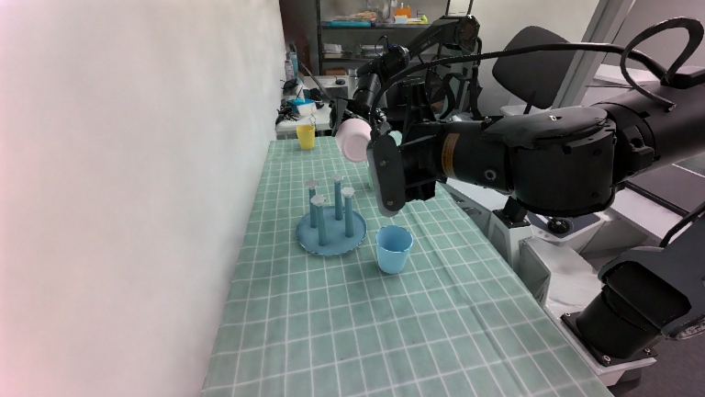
Out of the point at (532, 320) and the point at (670, 216), the one further from the camera is the point at (670, 216).
The distance from the camera to the blue cup stand @ (351, 230) is 599 mm.
Of the light blue cup @ (398, 239) and the point at (688, 76), the more remote from the camera is the light blue cup @ (398, 239).
Along the camera's viewing axis, the point at (584, 294) is 502 mm out.
Comparing the point at (151, 71) and the point at (311, 119), the smaller distance from the camera belongs to the point at (151, 71).
The point at (307, 337) has a depth from the camera of 422 mm.
From the point at (584, 294) to the light blue cup @ (398, 239) it is 392 mm.
